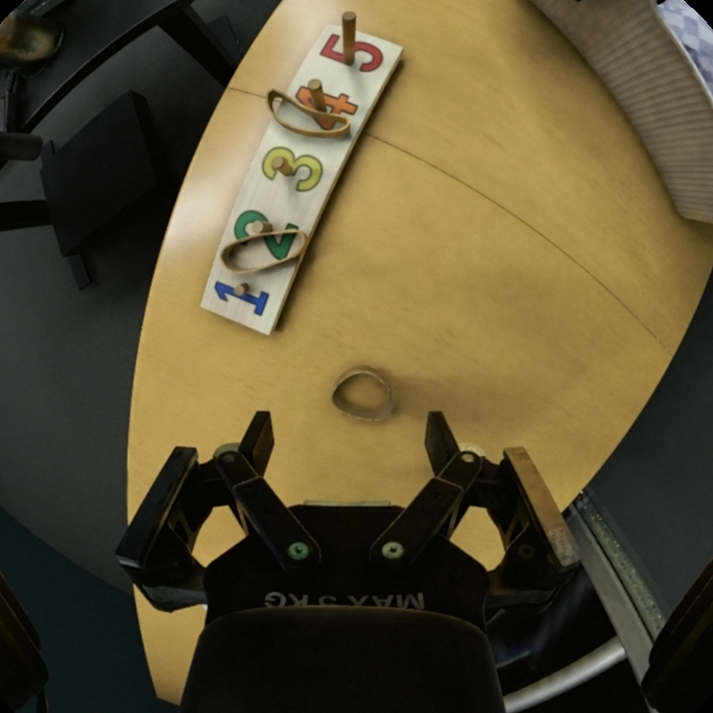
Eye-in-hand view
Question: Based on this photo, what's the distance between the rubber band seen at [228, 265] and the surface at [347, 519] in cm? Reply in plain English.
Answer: The distance of the rubber band seen at [228, 265] from the surface at [347, 519] is about 16.2 centimetres.

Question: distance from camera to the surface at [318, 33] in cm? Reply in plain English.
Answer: The range from the camera to the surface at [318, 33] is 15.3 centimetres.

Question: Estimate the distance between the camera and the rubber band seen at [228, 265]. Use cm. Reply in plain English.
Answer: The distance between the lens and the rubber band seen at [228, 265] is 19.3 centimetres.

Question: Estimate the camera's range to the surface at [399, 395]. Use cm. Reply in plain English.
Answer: From where the picture was taken, the surface at [399, 395] is about 25.0 centimetres away.

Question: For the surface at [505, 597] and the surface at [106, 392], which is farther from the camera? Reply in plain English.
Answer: From the camera's viewpoint, the farther of the surface at [505, 597] and the surface at [106, 392] is the surface at [106, 392].

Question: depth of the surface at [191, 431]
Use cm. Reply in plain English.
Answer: From where the picture was taken, the surface at [191, 431] is about 26.4 centimetres away.

